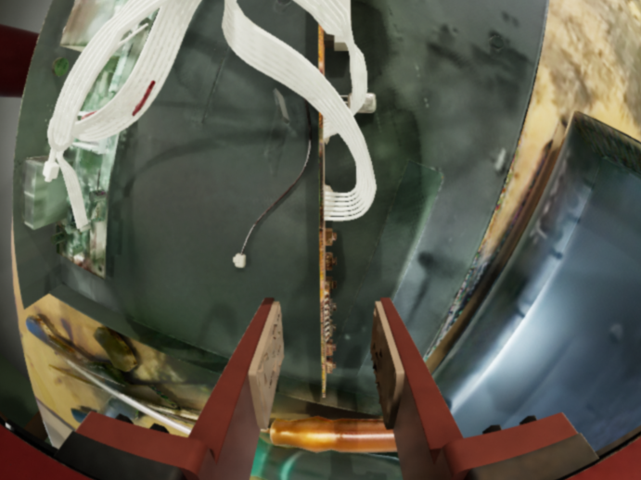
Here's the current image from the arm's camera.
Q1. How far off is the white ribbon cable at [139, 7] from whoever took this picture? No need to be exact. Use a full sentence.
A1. Seen from the camera, the white ribbon cable at [139, 7] lies at a depth of 0.03 meters.

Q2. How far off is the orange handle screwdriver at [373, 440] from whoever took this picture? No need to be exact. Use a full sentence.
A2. Seen from the camera, the orange handle screwdriver at [373, 440] lies at a depth of 0.12 meters.

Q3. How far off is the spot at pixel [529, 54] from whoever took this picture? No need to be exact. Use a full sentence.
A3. Seen from the camera, the spot at pixel [529, 54] lies at a depth of 0.09 meters.

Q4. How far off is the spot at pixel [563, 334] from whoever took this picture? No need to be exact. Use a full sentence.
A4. Seen from the camera, the spot at pixel [563, 334] lies at a depth of 0.12 meters.

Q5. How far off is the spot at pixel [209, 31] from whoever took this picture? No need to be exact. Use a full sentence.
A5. Seen from the camera, the spot at pixel [209, 31] lies at a depth of 0.10 meters.

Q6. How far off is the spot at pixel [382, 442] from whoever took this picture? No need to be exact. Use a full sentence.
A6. Seen from the camera, the spot at pixel [382, 442] lies at a depth of 0.12 meters.

